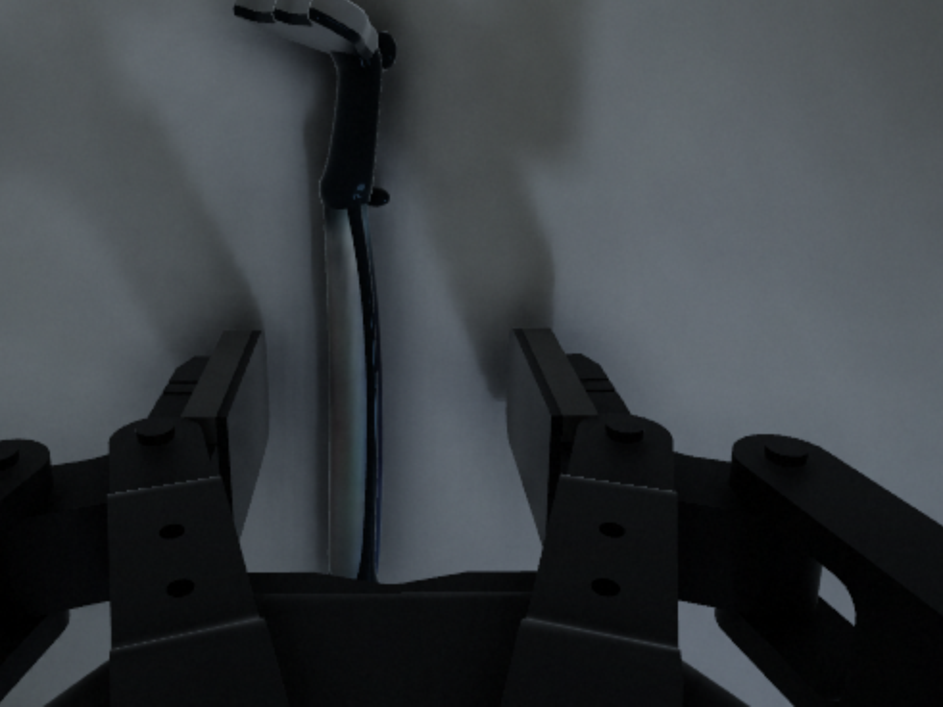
The TCP must translate sideways to align with the surface at column 869, row 183, by 0.083 metres right.
To be in line with the surface at column 673, row 70, the fingertips should slide 0.047 metres right.
The approach-axis offset between the TCP and the surface at column 869, row 183 is 0.008 metres.
Ignoring sideways offset, the surface at column 673, row 70 is ahead of the fingertips along the gripper's axis by 0.007 metres.
Judging by the wrist camera, the tool tip reaches alignment with the surface at column 869, row 183 by moving up.
